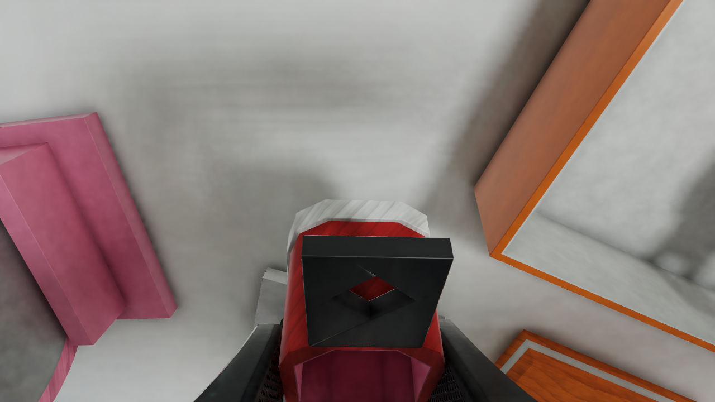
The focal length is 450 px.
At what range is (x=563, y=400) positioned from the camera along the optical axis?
0.192 meters

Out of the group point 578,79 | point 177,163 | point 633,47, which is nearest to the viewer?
point 633,47

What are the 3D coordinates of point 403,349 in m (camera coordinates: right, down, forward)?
(0.009, 0.029, 0.087)

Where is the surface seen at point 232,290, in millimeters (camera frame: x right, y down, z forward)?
(-59, 43, 214)

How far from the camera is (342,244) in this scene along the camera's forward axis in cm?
6.5

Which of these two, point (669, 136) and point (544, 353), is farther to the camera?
point (544, 353)

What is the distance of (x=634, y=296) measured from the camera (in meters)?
0.143

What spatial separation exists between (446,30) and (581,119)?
0.188 feet

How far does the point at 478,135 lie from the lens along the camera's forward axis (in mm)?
164

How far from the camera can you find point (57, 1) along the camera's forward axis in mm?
160

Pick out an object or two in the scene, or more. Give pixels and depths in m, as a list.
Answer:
- pink stand [75, 258]: 0.187 m
- shoe [335, 323]: 0.078 m

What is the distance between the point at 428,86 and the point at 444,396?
103 mm

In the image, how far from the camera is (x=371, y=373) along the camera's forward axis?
12.0 centimetres

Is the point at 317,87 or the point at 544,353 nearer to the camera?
the point at 317,87

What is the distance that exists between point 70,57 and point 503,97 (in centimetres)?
16.1

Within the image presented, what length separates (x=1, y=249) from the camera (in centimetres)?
17.2

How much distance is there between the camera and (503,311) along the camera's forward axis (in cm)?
20.0

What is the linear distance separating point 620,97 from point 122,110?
0.182m
